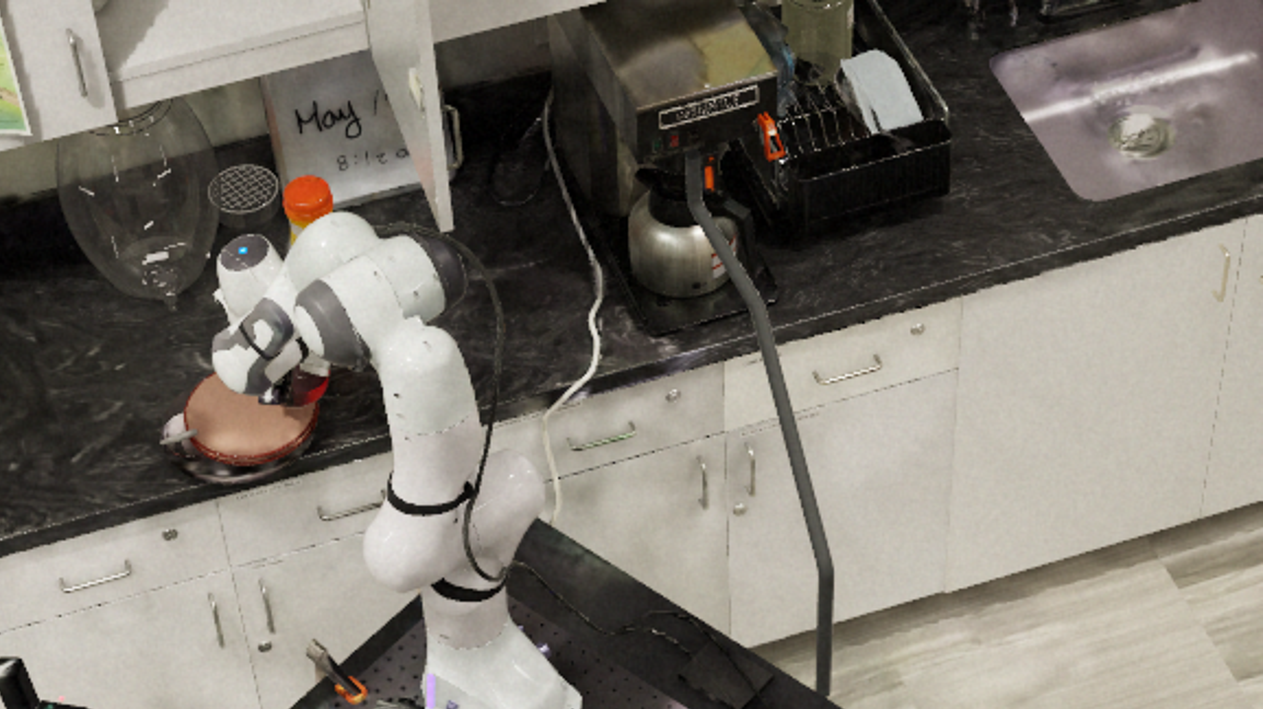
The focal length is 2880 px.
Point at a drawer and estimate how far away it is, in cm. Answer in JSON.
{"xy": [58, 574], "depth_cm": 424.1}
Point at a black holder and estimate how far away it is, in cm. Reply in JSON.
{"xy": [848, 187], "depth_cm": 438.2}
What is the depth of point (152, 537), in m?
4.249
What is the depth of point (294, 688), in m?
4.587
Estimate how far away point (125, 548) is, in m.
4.248
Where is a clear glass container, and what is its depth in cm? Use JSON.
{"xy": [165, 184], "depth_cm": 427.3}
